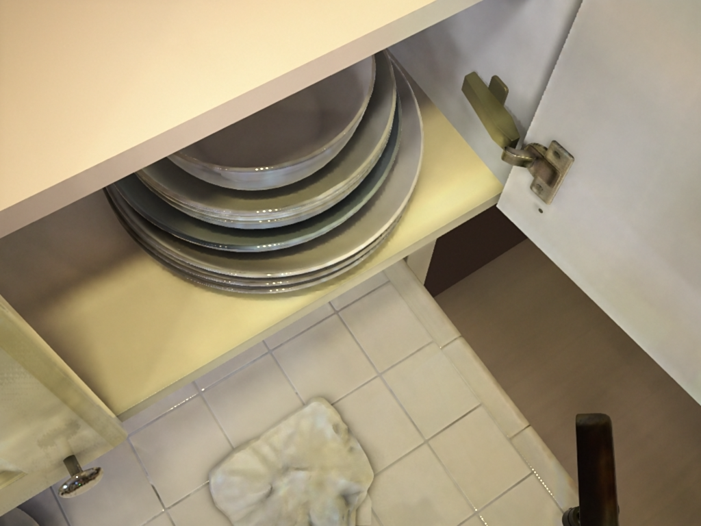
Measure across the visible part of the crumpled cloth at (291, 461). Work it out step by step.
Physical span ≈ 19.6 cm
Endpoints: (219, 461), (368, 461)
Apparent span = 368 - 219 = 149 px
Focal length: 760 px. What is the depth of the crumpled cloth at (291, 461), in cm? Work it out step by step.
Depth = focal length × physical span / apparent span = 760 × 19.6 / 149 = 100.0 cm
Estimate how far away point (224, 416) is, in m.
1.042
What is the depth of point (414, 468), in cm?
101.9
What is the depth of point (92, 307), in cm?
58.0
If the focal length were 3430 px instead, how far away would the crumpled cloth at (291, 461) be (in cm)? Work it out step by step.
Depth = focal length × physical span / apparent span = 3430 × 19.6 / 149 = 451.2 cm
